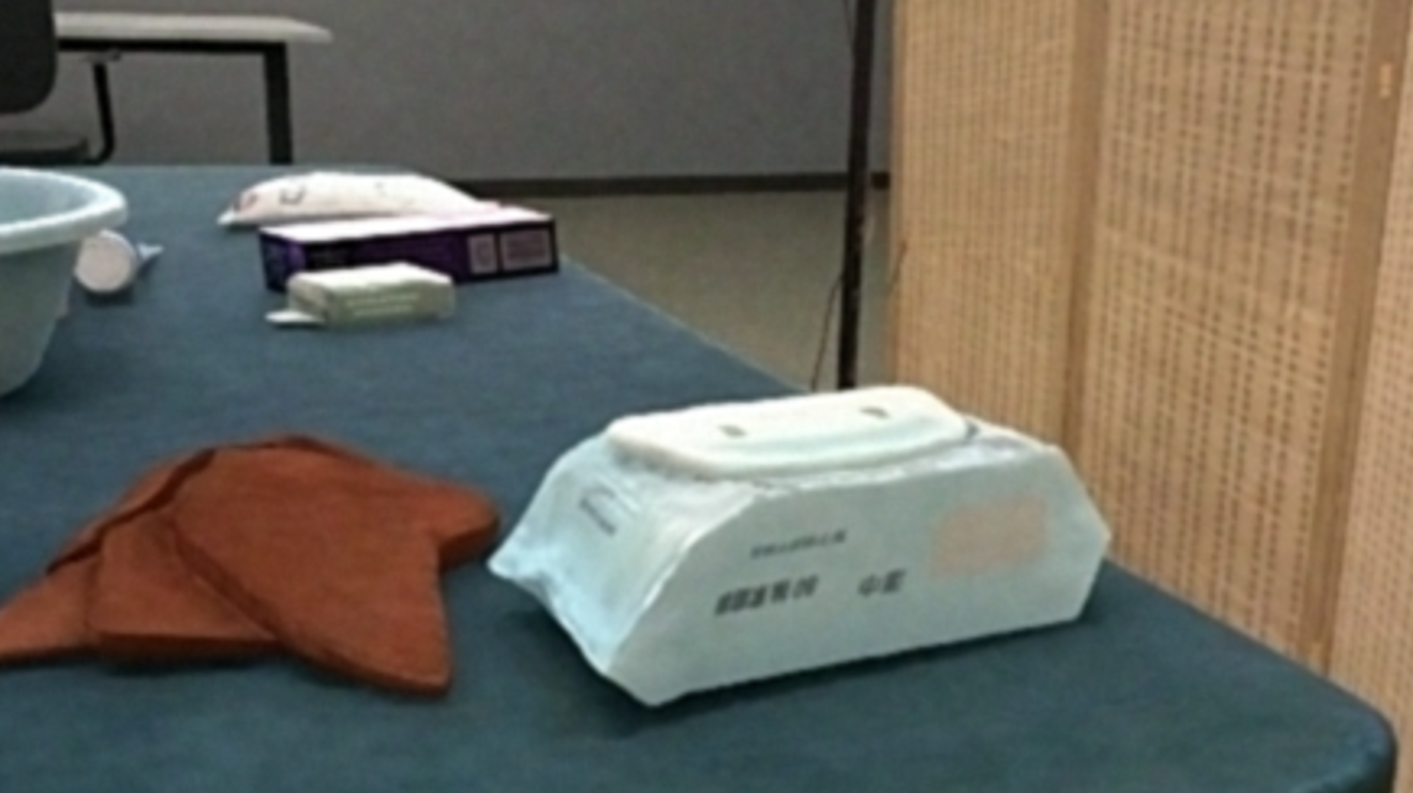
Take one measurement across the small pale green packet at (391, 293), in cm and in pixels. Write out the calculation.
Physical span: about 9.1 cm
Edges: (289, 304), (451, 288)
Apparent span = sqrt((451 - 289)^2 + (304 - 288)^2) = 163 px
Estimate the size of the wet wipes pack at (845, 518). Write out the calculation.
Physical span: about 18.7 cm
Edges: (523, 585), (1074, 472)
Apparent span = sqrt((1074 - 523)^2 + (585 - 472)^2) = 562 px
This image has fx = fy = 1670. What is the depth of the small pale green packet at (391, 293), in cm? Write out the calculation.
Depth = focal length * physical span / apparent span = 1670 * 9.1 / 163 = 93.2 cm
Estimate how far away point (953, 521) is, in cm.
53.4
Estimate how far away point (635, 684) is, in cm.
47.5
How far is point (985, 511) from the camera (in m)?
0.542
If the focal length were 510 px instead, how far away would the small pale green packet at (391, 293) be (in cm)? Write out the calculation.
Depth = focal length * physical span / apparent span = 510 * 9.1 / 163 = 28.5 cm
